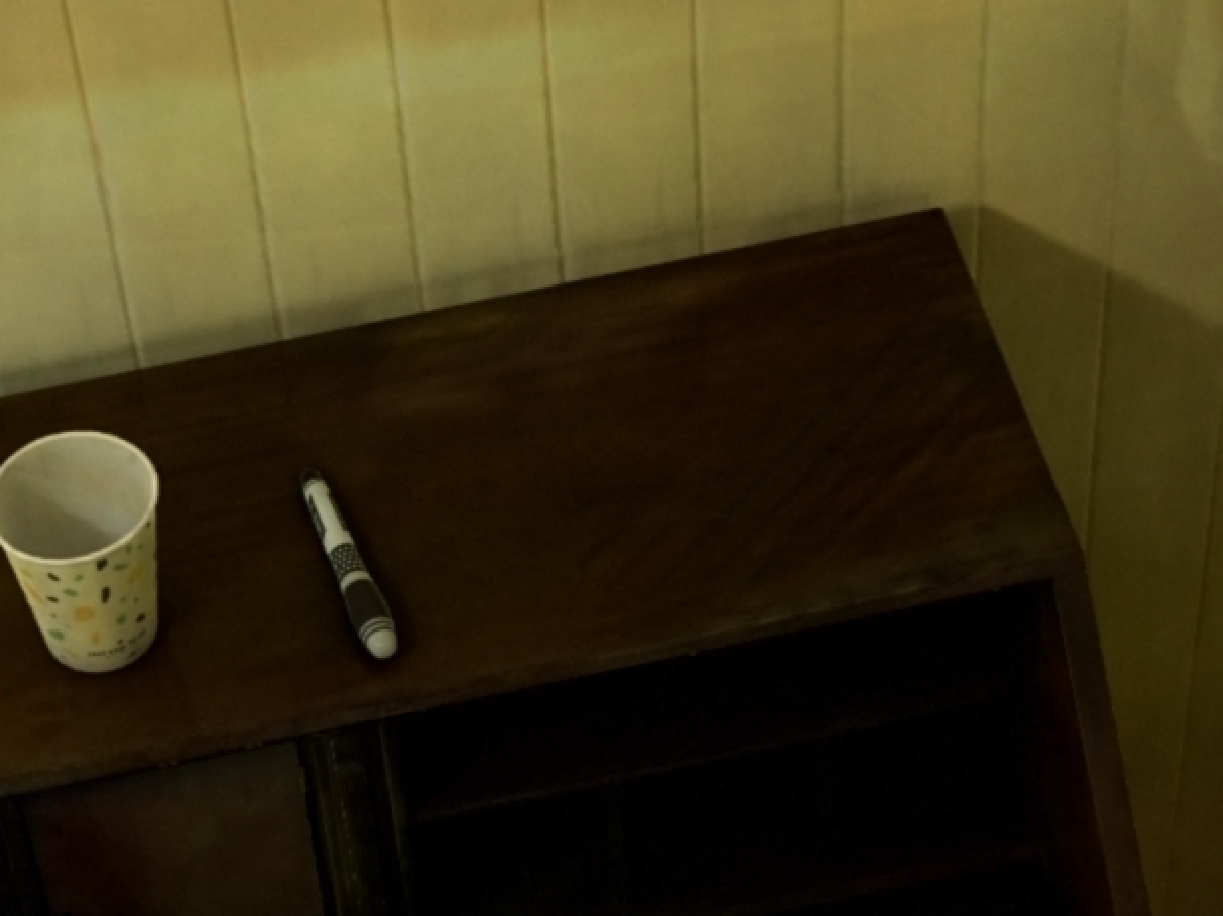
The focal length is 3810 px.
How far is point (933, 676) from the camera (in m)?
2.124
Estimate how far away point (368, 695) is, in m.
1.995
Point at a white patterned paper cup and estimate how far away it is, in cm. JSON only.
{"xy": [107, 569], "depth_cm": 194.5}
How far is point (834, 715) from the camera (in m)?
2.112
